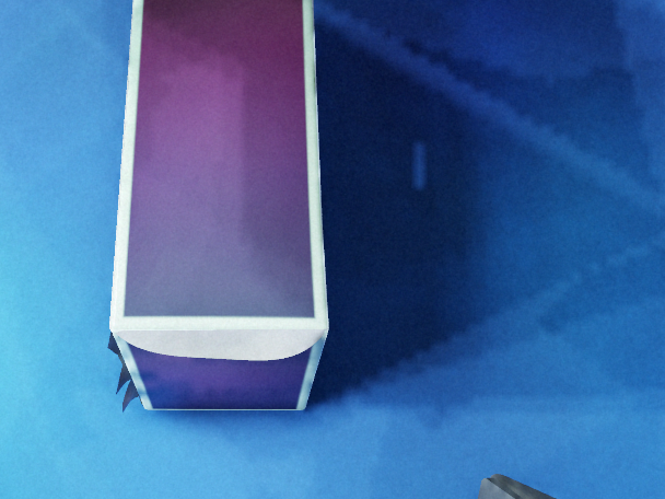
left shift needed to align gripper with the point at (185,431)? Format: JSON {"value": true}
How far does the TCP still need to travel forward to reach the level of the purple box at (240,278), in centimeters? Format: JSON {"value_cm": 3.9}
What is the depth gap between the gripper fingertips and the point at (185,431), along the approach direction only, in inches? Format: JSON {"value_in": 2.2}
